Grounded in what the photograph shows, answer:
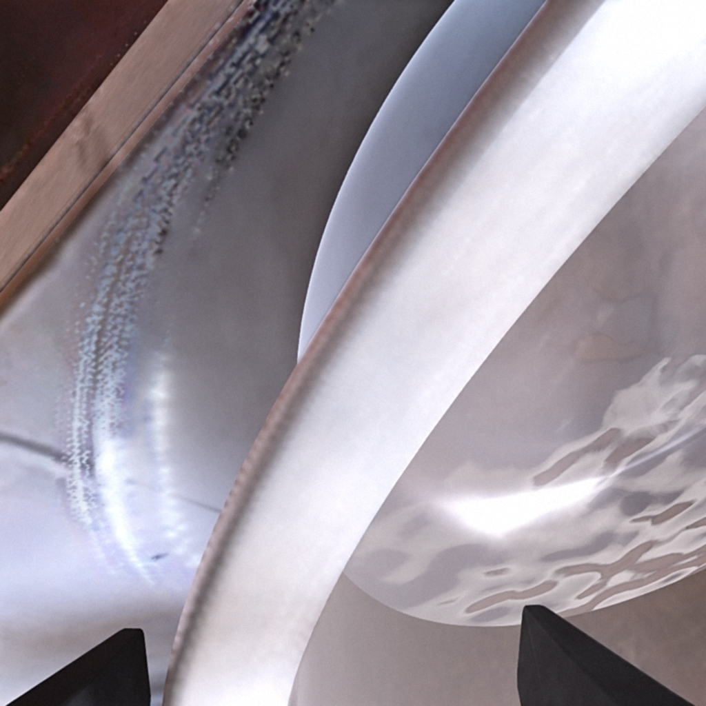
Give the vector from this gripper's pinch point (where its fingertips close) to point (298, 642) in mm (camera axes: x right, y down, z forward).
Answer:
(-3, -15, -29)

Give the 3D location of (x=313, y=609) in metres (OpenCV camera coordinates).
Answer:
(-0.004, 0.025, 0.063)

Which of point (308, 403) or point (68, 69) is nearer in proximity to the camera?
point (308, 403)

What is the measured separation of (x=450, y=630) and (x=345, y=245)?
0.492 ft

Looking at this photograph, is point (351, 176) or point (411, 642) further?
point (411, 642)

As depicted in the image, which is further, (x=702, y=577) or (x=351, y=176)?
(x=702, y=577)

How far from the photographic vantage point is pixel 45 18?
2.499 ft

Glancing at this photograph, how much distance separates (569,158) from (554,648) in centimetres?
6.3

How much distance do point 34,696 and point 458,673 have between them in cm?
15.9

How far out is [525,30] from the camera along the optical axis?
35 mm

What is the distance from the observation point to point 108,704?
0.263 feet

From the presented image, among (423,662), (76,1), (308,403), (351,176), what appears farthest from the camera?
(76,1)

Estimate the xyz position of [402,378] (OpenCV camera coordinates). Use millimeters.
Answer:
(4, 2, 46)

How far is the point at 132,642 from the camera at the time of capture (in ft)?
0.291

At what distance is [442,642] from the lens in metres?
0.203

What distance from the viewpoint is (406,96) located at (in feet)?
0.345

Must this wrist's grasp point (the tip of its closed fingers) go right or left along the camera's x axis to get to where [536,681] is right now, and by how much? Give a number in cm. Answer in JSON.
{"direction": "right", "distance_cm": 2.7}

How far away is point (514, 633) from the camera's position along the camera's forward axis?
0.742 ft

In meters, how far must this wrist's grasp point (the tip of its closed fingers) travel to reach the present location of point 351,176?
0.078

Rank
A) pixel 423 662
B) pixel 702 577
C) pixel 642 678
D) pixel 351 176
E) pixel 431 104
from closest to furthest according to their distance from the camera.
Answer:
pixel 642 678 < pixel 431 104 < pixel 351 176 < pixel 423 662 < pixel 702 577

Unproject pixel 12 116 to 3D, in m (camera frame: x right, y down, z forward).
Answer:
(-0.422, -0.293, 0.814)

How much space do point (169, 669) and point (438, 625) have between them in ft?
0.524

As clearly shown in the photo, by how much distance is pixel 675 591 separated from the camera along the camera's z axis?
25.1cm

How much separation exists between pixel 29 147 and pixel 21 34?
13.6cm

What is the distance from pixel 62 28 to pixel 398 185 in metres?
0.845

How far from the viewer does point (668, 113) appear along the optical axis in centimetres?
3.9

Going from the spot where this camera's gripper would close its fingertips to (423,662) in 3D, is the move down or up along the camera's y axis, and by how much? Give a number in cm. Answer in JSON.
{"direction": "down", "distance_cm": 4.6}
